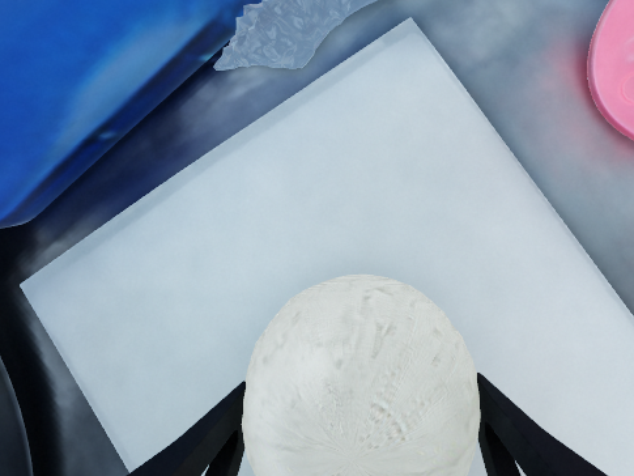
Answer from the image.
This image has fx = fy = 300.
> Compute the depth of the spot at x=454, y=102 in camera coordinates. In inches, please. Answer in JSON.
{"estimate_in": 5.5}
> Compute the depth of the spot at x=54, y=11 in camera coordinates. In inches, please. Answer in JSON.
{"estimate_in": 4.1}
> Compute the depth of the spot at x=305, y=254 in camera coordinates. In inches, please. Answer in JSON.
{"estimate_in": 6.3}
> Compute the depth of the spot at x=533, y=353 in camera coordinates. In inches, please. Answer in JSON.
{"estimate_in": 5.5}
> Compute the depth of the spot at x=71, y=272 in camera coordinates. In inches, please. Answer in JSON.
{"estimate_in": 7.3}
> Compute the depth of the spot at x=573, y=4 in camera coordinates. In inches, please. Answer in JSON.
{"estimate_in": 5.0}
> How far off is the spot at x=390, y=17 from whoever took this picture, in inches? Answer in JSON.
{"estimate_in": 5.8}
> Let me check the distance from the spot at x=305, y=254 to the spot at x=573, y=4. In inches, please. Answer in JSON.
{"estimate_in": 8.0}
